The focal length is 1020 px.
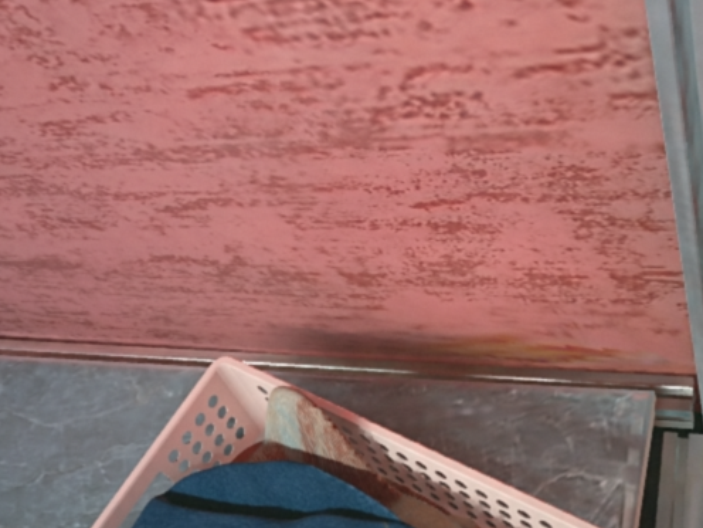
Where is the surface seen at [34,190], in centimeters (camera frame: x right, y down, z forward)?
(-22.5, -5.2, 75.4)

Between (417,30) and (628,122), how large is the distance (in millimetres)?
127

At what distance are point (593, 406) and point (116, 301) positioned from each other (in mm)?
409

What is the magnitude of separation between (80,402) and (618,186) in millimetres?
540

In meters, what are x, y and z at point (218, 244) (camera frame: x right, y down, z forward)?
(-0.096, -0.014, 0.756)

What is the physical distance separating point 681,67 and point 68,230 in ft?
1.623

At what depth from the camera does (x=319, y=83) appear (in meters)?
0.578

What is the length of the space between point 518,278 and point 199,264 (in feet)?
0.814

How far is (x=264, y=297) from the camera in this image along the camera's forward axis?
0.810 m

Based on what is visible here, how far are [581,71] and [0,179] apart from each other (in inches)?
17.16

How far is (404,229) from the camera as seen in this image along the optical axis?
26.77 inches

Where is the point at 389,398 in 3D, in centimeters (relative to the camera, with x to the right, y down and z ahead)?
(3.1, 10.7, 81.2)

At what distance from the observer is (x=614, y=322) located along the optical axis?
71.6cm

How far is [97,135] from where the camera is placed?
67.4 centimetres

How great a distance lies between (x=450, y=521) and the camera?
27.13 inches

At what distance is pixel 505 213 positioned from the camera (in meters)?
0.639

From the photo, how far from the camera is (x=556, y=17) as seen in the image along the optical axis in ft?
1.629

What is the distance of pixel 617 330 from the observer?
724 mm
